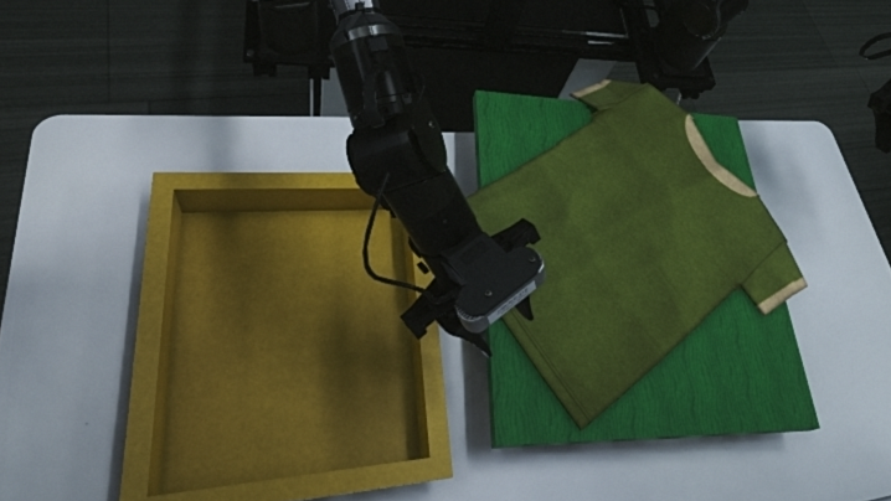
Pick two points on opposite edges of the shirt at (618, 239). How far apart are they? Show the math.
Real span ~ 30.4 cm
Opposite edges: (557, 142), (682, 339)
Span in the image = sqrt((682 - 557)**2 + (339 - 142)**2) = 233 px
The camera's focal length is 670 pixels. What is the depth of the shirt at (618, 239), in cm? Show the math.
Distance from the camera = focal length * real span / span in the image = 670 * 30.4 / 233 = 87.4 cm
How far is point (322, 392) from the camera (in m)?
0.756
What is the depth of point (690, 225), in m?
0.921
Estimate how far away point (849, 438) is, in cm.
92.9
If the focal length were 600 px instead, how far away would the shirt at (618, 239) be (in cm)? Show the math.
Distance from the camera = focal length * real span / span in the image = 600 * 30.4 / 233 = 78.3 cm
